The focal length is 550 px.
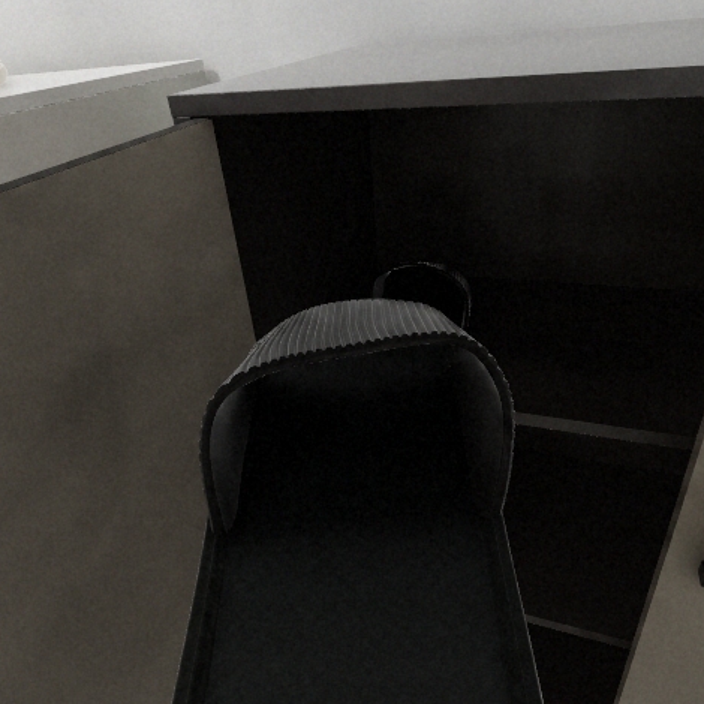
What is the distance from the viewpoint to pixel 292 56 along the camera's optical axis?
0.583 metres

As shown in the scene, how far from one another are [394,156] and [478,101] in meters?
0.347

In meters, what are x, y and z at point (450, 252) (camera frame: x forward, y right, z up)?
(0.622, 0.109, 0.111)

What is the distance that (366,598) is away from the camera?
149 millimetres

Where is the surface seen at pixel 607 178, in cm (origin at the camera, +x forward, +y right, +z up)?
(53.1, 24.3, 16.5)

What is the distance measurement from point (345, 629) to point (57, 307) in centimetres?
16.6

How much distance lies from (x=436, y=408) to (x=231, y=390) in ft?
0.303

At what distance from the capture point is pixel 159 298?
277 mm

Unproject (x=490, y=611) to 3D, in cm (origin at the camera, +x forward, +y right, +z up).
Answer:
(14.3, 3.5, -6.7)

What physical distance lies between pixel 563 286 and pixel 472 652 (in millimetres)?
513

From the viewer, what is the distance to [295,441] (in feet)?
0.679

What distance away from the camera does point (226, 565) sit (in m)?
0.157

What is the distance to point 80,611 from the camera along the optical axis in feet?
0.814

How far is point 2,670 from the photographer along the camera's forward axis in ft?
0.697

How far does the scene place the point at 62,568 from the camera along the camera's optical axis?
23.5cm

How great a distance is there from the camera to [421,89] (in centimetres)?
25.8
